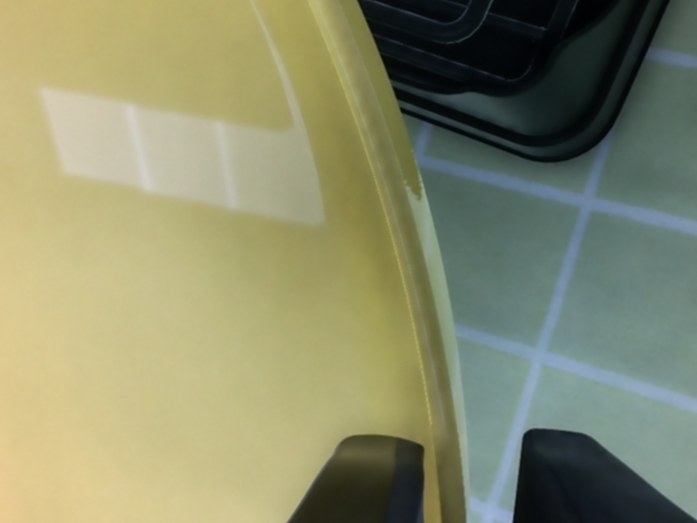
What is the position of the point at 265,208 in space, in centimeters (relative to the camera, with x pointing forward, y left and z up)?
(9.3, 0.7, 0.4)

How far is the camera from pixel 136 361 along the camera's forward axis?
0.10 m

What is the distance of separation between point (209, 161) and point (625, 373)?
186 mm

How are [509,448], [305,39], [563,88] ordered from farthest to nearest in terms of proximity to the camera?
[509,448]
[563,88]
[305,39]

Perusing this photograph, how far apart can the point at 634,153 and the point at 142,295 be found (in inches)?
7.56

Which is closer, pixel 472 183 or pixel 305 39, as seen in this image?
pixel 305 39

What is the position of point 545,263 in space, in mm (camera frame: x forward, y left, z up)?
(275, -49, 0)

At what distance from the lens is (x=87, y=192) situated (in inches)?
3.98

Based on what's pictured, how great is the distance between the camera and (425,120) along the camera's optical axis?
29.1 centimetres

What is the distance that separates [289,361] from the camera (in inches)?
3.79

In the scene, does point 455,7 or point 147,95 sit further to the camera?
point 455,7

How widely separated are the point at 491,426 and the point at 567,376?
0.02 metres

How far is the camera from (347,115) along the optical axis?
0.283 feet

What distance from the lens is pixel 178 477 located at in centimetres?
10.5

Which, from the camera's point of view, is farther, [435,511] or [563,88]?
[563,88]

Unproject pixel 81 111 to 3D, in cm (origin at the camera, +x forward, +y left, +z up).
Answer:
(9.9, 2.4, 1.3)

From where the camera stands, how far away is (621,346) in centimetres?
26.3

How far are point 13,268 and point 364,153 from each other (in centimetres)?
4.0

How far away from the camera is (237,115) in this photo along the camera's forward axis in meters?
0.09

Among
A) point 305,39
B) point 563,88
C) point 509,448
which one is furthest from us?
point 509,448

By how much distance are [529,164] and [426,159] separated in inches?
1.11

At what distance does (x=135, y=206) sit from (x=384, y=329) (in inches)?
1.00

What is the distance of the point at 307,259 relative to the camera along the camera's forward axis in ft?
0.30
